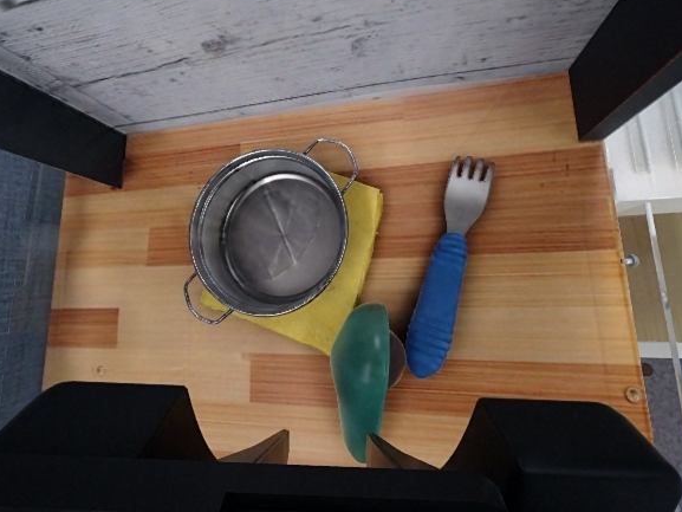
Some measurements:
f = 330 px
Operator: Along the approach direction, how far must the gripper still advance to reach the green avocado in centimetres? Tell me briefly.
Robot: Roughly 1.9 cm ahead of the tips.
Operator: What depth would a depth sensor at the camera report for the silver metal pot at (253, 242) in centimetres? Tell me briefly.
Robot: I'd estimate 22.5 cm.
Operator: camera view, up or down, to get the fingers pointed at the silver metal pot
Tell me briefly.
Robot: Up.
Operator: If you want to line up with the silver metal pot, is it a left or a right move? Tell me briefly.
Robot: For the silver metal pot, it's left.
